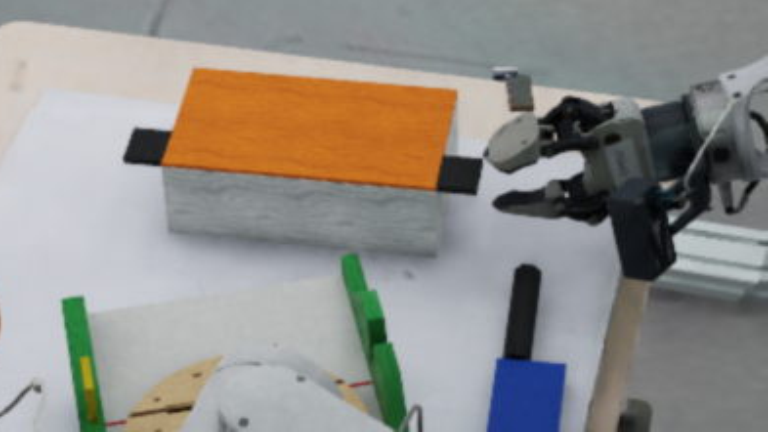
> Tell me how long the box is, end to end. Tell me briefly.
27cm.
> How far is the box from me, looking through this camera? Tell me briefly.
194cm or so.
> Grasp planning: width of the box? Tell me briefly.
It measures about 14cm.
